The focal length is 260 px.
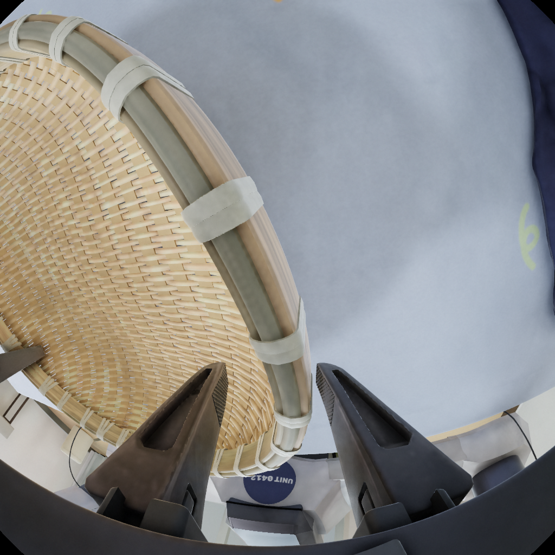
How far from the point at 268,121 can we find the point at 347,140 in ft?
0.146

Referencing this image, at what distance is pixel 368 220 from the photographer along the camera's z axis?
0.470 ft

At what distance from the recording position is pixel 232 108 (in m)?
0.123

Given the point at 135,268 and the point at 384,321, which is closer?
the point at 135,268

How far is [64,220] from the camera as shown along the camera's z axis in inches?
5.49

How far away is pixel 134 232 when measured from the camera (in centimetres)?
13.3

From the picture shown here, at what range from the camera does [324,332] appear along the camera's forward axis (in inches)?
7.34

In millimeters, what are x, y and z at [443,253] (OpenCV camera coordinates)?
(108, -16, 144)

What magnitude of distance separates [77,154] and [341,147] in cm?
15.3

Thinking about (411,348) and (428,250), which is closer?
(428,250)

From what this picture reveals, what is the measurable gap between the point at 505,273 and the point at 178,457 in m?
0.218

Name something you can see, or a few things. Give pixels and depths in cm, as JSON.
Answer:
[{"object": "tan woven basket", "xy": [116, 89], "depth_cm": 2.7}]

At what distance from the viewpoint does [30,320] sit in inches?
6.40

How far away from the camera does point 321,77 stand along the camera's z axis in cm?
10.9

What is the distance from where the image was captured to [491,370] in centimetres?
18.5

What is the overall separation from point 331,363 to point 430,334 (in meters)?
0.083

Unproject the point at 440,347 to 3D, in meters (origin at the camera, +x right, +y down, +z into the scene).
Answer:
(0.134, 0.058, 0.179)

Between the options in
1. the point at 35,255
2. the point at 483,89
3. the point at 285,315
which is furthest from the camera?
the point at 35,255
